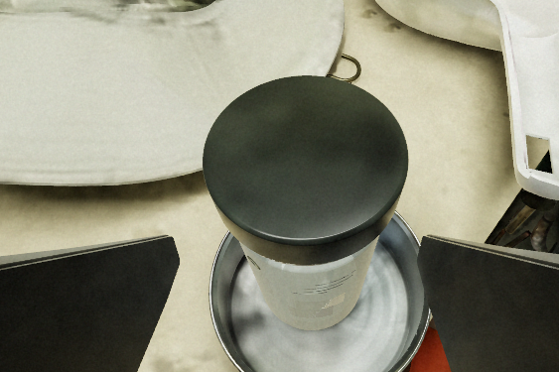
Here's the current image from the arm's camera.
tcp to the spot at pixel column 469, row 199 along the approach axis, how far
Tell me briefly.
0.078m more.

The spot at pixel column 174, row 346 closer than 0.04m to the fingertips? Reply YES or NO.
NO

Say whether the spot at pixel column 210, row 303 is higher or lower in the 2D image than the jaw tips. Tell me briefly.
The spot at pixel column 210, row 303 is lower in the 2D image.

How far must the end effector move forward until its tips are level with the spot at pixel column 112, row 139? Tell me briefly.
0.075m more.

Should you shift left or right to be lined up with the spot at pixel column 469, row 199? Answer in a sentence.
That's right.

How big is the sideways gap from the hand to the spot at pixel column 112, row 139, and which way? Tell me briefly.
Estimate: 0.089m left.

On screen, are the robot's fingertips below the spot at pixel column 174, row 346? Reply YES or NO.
NO.

